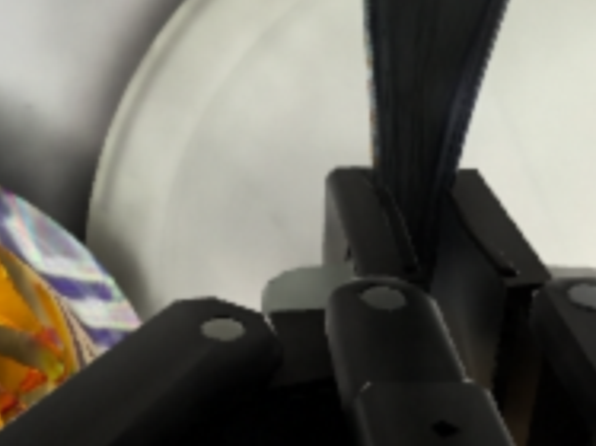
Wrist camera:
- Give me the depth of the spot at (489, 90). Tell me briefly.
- Maybe 28.0 centimeters.
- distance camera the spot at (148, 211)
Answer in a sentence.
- It's about 26.8 centimeters away.
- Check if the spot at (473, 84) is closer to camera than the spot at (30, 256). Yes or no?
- Yes.
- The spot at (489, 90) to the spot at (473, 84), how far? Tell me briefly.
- Somewhere around 13.2 centimeters.
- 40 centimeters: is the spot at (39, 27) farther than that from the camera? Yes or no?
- No.
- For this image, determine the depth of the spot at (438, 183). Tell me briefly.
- 15.9 centimeters or so.
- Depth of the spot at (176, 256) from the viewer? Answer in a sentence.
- The camera is 28.3 centimeters from the spot at (176, 256).
